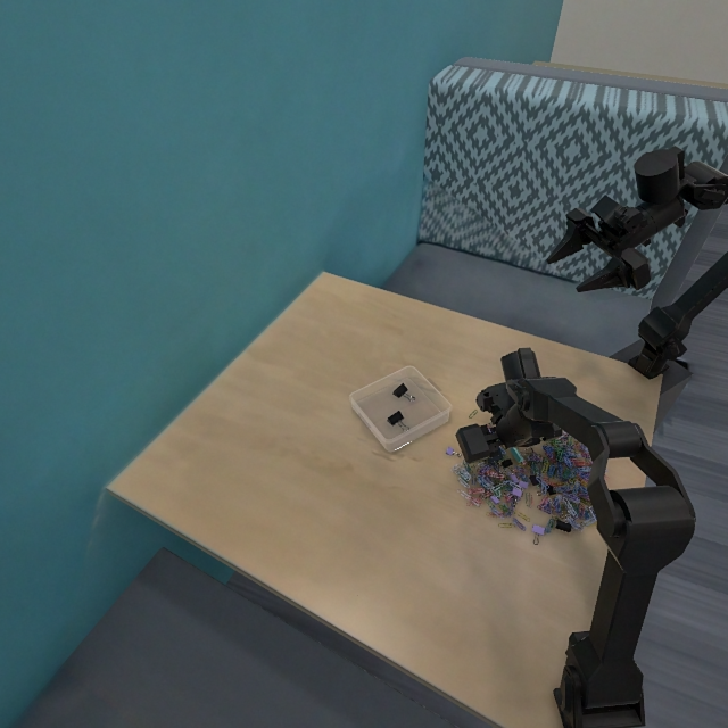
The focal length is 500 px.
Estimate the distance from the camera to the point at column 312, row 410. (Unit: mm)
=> 1078 mm
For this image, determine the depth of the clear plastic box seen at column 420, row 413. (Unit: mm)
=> 1065 mm
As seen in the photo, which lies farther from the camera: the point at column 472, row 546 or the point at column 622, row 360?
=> the point at column 622, row 360
